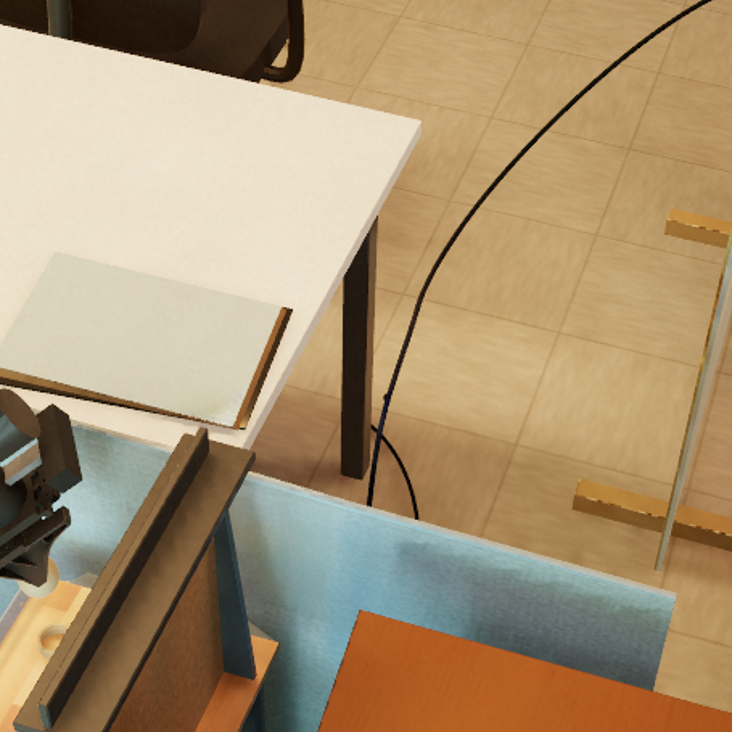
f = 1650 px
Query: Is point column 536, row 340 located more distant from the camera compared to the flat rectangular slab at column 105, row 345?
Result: Yep
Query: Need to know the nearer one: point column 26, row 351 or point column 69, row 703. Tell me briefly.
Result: point column 69, row 703
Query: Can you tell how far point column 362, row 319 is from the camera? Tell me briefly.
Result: Looks like 2.53 m.
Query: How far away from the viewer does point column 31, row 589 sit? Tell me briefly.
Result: The depth is 1.73 m.
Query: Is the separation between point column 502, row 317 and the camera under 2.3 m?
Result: Nope
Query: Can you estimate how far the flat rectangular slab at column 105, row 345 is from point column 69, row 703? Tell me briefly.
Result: I'd say 0.66 m.
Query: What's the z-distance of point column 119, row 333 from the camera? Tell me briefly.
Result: That's 1.98 m.
